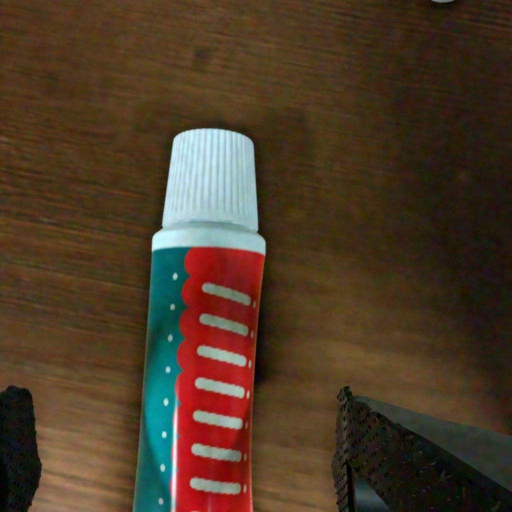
Tell me the end-effector-frame translation to the spot at 345,241. Answer in millimeters.
=> 29 to the right; 26 up; 28 forward
In the camera on the hand, the spot at 317,210 is how much up or down from the gripper center line? Answer in millimeters.
=> 32 up
tool tip to the spot at 432,144, in tool frame
Answer in millimeters.
=> 48 to the right; 45 up; 35 forward
